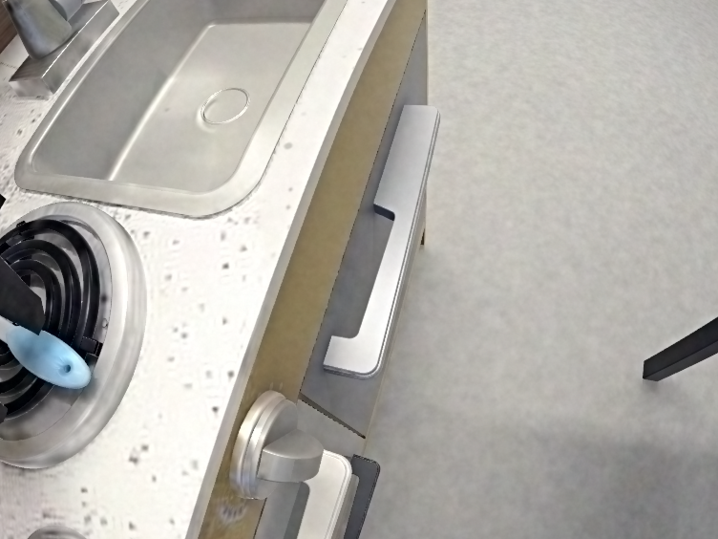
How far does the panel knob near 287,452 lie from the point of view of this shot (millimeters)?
Approximately 185mm.
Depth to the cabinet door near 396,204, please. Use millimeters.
That's 344mm.
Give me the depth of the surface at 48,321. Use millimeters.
I'd estimate 162mm.
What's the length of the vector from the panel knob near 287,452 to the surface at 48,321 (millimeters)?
About 118mm apart.
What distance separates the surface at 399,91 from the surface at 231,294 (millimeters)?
The distance is about 251mm.
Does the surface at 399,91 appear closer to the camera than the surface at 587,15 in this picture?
Yes
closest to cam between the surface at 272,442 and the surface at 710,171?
The surface at 272,442 sits closer.
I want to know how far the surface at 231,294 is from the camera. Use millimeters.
Around 179mm.
